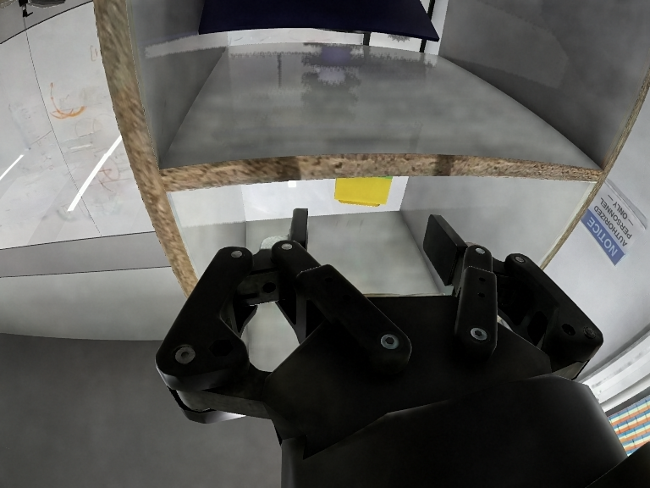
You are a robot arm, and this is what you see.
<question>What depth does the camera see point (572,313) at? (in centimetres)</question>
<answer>8.2</answer>
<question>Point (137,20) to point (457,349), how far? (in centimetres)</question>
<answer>14.7</answer>
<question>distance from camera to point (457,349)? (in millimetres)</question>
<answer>71</answer>
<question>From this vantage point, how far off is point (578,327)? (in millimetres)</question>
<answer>75</answer>
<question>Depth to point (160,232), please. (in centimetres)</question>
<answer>13.5</answer>
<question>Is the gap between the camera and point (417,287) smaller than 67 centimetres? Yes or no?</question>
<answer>yes</answer>
